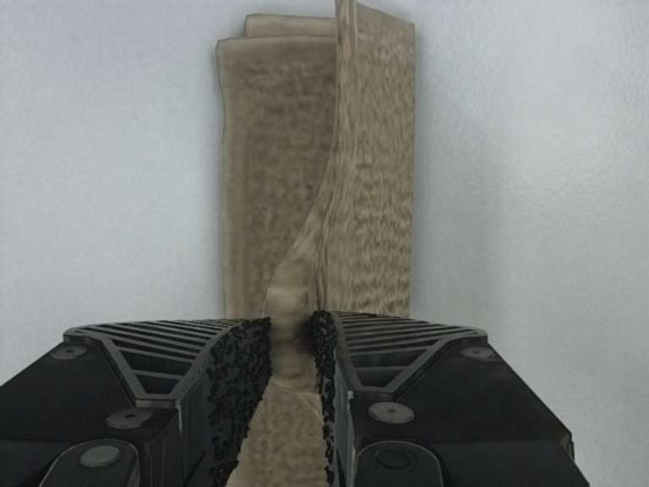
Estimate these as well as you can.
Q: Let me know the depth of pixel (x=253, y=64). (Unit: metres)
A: 0.210 m
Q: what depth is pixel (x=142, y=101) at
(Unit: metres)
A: 0.215 m
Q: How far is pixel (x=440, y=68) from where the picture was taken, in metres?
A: 0.219 m
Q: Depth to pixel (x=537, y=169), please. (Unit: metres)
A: 0.227 m
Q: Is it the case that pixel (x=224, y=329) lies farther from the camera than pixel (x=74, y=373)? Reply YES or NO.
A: YES
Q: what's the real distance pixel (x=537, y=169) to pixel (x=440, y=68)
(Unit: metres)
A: 0.058 m
